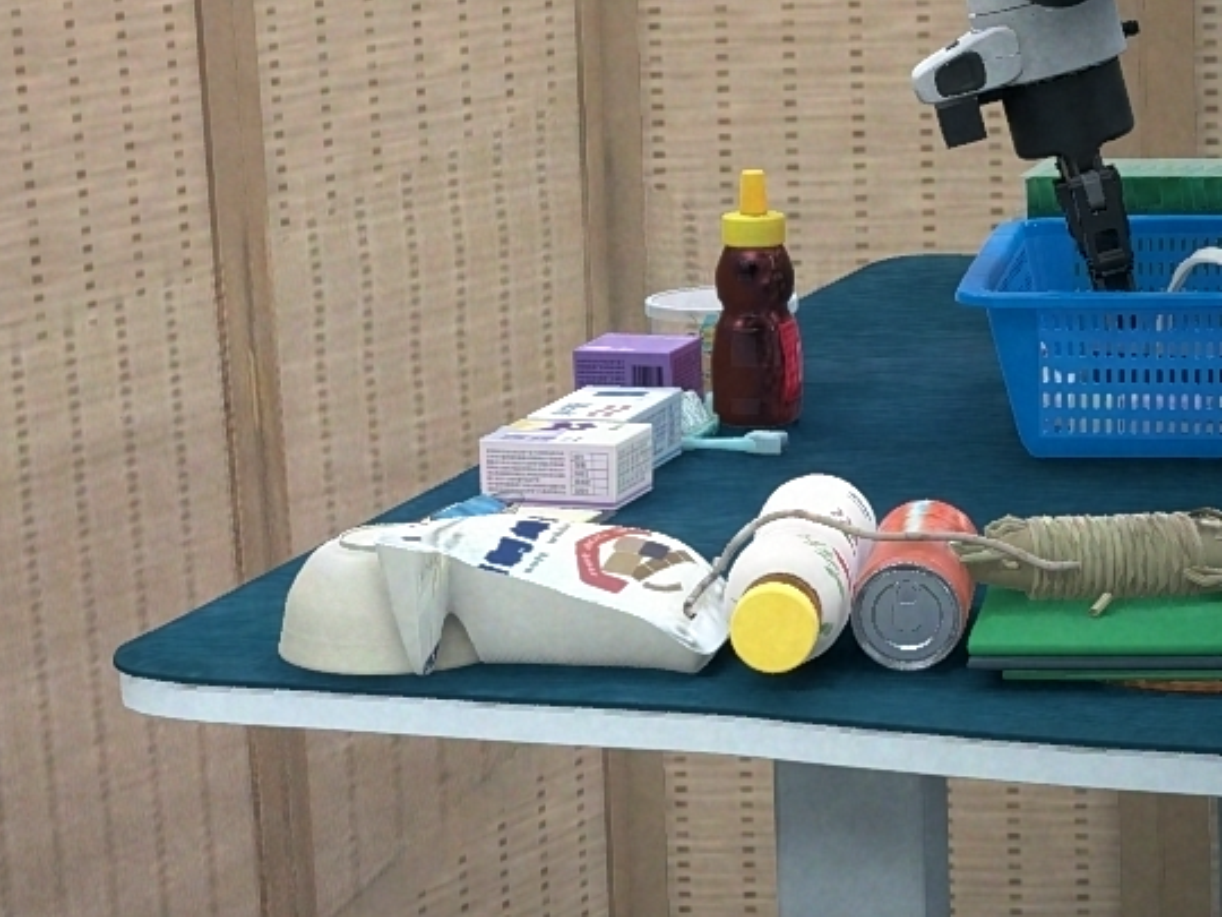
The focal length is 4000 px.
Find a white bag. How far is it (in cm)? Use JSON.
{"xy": [442, 564], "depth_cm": 195.3}
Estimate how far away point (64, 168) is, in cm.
307.3
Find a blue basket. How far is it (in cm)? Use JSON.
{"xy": [1042, 306], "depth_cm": 234.8}
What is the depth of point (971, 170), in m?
3.58
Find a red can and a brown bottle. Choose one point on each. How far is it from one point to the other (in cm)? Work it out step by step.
Red can: pixel (892, 626), depth ≈ 192.1 cm
Brown bottle: pixel (745, 286), depth ≈ 253.2 cm
Offset across the image ≈ 18.5 cm
Depth offset = 253.2 - 192.1 = 61.1 cm
Distance = √(offset across the image² + depth offset²) = √(18.5² + 61.1²) = 63.8 cm
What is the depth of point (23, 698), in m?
3.06
